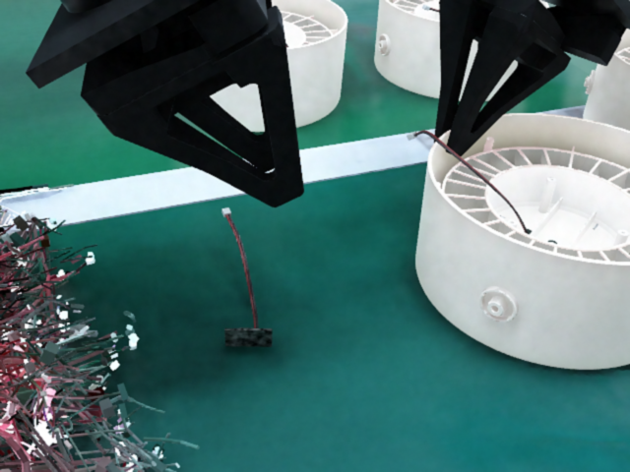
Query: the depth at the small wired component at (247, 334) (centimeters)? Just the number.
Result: 32.3
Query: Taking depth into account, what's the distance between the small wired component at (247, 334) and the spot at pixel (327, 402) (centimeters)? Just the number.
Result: 5.0
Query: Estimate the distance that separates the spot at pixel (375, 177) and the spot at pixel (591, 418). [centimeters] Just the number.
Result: 21.2
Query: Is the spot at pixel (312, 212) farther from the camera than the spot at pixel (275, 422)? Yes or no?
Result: Yes
